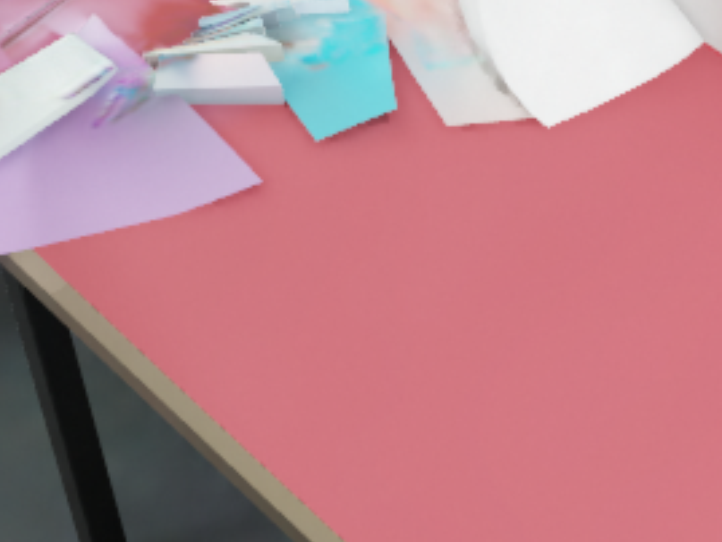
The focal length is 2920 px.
the white rectangular block @ (38, 100) distance from the surface at (159, 393)	37cm
the purple sheet @ (111, 154) distance to camera	257cm
the surface at (256, 532)–the purple sheet @ (111, 154) distance	75cm
